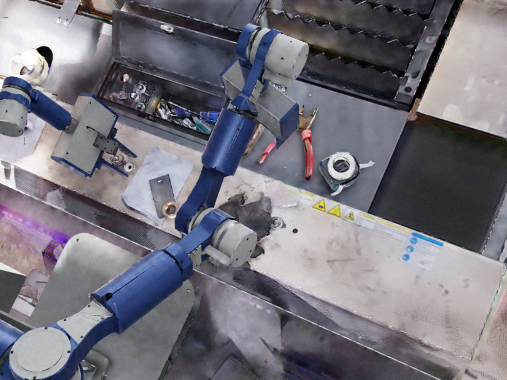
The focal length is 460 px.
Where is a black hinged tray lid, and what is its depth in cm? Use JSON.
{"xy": [211, 55], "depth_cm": 111.4}
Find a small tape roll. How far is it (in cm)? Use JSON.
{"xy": [344, 175], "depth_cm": 97.4}
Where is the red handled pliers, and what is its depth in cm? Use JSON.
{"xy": [309, 158], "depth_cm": 104.0}
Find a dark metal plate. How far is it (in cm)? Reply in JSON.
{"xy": [163, 197], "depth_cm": 108.9}
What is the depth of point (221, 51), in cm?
109.6
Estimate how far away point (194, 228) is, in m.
0.700
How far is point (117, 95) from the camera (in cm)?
124.8
